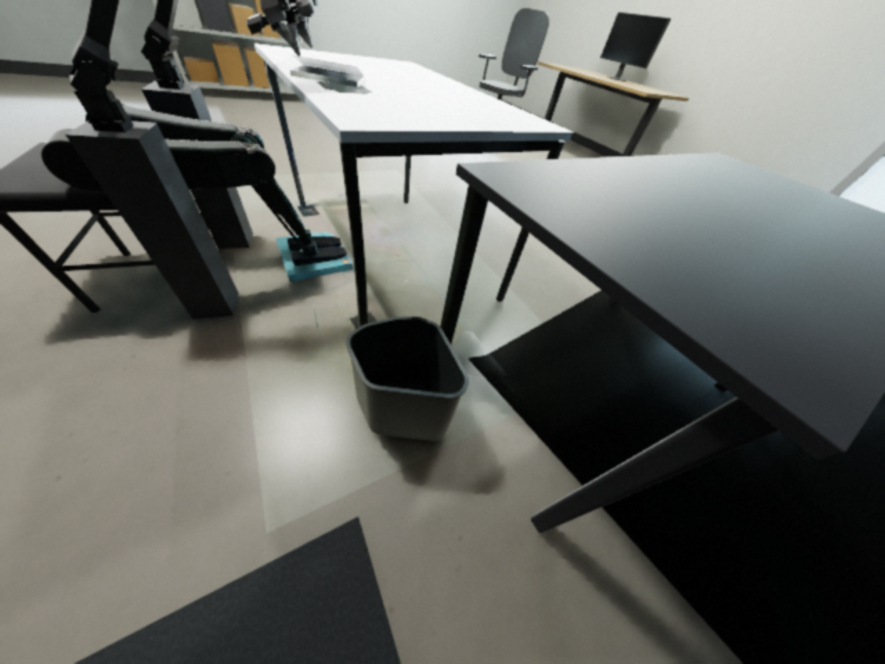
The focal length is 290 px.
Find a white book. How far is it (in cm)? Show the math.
Location: (331, 69)
Edge pixels: (297, 66), (364, 78)
Span in the image = sqrt((364 - 297)^2 + (78 - 66)^2) = 68 px
True span ≈ 22.9 cm
Distance from the camera = focal length * true span / span in the image = 290 * 22.9 / 68 = 97.7 cm
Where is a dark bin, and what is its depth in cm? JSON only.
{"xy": [414, 379], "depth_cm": 110.3}
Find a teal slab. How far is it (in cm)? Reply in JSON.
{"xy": [321, 267], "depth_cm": 142.1}
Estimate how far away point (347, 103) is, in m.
0.82
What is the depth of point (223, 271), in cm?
114.7
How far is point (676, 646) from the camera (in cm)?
70.8
